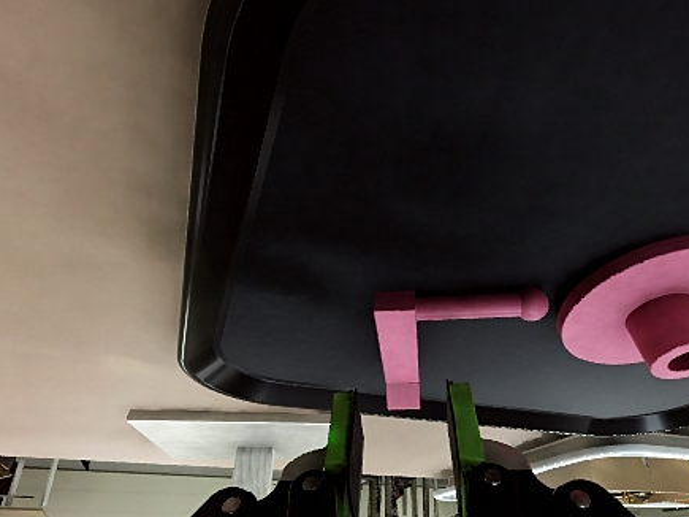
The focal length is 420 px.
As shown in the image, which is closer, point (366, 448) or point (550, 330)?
point (550, 330)

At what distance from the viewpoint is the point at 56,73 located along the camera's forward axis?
101 mm

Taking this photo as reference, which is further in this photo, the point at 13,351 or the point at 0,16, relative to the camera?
the point at 13,351

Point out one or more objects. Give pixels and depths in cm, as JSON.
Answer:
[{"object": "pink rod", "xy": [396, 324], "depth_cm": 16.6}, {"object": "pink disc", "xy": [650, 292], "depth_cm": 14.4}]

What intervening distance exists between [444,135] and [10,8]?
0.311ft

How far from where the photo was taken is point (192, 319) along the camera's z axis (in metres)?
0.17

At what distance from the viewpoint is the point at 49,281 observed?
0.17 meters

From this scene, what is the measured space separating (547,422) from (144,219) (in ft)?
0.97

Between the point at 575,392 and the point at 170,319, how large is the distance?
0.796 feet

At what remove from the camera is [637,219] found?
0.13 m

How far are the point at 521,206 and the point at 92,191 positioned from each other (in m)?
0.13

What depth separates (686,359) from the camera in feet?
0.48

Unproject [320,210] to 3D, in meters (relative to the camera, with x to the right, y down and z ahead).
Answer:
(-0.006, -0.015, 0.129)

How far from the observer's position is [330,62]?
0.297 ft

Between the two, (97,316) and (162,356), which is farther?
(162,356)

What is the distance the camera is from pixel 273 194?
0.12 m

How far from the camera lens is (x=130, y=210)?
0.14 meters

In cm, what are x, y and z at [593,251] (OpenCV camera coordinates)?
(8.7, -0.3, 14.1)
